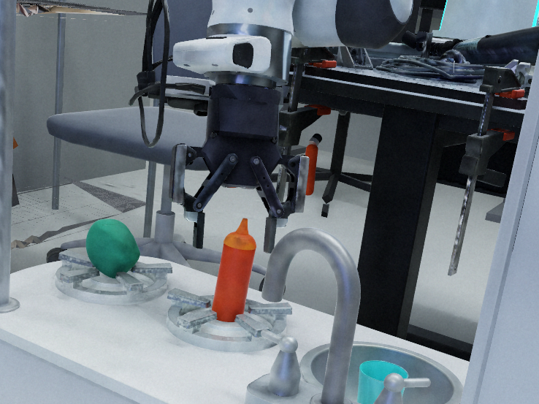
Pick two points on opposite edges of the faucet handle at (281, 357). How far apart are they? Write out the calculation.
True span ~ 5.4 cm
Edges: (278, 335), (287, 396)
Span in pixels = sqrt((287 - 278)**2 + (396 - 335)**2) = 62 px
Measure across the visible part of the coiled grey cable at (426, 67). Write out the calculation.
True span ~ 13.0 cm
Edges: (382, 63), (474, 72)
Span in pixels = sqrt((474 - 382)**2 + (72 - 63)**2) = 92 px
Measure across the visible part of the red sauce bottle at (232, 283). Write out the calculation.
True span ~ 8.2 cm
Edges: (225, 322), (239, 249)
Span in pixels = sqrt((239 - 225)**2 + (322 - 249)**2) = 74 px
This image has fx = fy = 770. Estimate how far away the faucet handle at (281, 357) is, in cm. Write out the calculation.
Depth = focal length * true span / span in pixels = 770 * 5.4 / 62 = 67.1 cm
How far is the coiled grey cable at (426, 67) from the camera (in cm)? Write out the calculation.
Depth = focal length * true span / span in pixels = 770 * 13.0 / 92 = 108.8 cm
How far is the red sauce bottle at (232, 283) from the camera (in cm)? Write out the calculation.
Depth = focal length * true span / span in pixels = 770 * 8.2 / 74 = 85.3 cm
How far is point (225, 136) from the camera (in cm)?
78.6
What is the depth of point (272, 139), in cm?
79.9
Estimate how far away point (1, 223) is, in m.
0.786
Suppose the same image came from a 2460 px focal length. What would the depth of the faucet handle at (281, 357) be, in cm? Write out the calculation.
Depth = focal length * true span / span in pixels = 2460 * 5.4 / 62 = 214.3 cm
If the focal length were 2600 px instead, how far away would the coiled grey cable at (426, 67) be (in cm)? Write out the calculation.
Depth = focal length * true span / span in pixels = 2600 * 13.0 / 92 = 367.4 cm
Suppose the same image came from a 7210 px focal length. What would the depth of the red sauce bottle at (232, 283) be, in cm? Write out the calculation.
Depth = focal length * true span / span in pixels = 7210 * 8.2 / 74 = 798.9 cm
